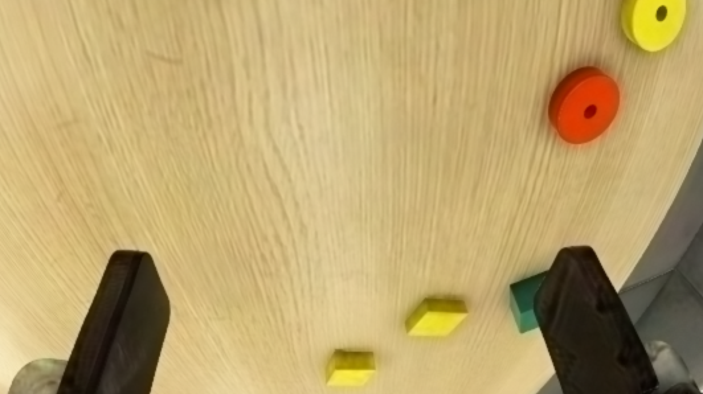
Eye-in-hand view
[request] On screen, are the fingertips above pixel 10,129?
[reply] No.
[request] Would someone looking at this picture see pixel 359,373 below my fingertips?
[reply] Yes.
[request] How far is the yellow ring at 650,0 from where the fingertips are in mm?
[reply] The gap between the jaw tips and the yellow ring at 650,0 is about 157 mm.
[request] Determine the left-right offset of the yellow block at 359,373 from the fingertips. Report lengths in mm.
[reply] In the left-right direction, the yellow block at 359,373 is displaced from the claw by 24 mm right.
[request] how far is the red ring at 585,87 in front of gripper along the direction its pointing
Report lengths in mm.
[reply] Measured along the approach axis, the fingertips are short of the red ring at 585,87 by 74 mm.
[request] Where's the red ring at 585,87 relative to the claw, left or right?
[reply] Relative to the end effector, the red ring at 585,87 falls on the right.
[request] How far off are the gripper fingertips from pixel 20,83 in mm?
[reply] Pixel 20,83 sits 156 mm from the gripper's fingertips.
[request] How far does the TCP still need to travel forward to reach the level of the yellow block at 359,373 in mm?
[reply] The yellow block at 359,373 lies ahead of the gripper tips, along the gripper axis, by 68 mm.
